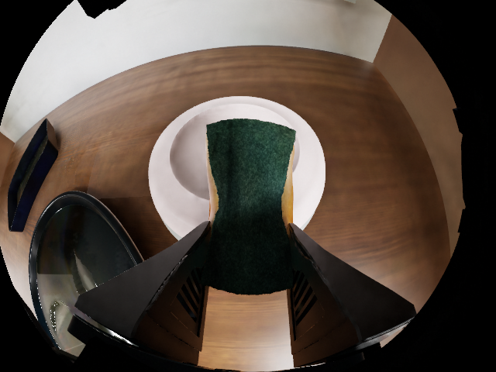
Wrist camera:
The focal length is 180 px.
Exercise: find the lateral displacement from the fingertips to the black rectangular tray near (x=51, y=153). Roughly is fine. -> 16 in to the left, more or less.
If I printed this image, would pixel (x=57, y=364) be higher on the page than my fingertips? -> No.
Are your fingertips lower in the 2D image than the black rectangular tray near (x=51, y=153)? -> Yes.
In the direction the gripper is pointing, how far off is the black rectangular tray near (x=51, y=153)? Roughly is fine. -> Roughly 4 in.
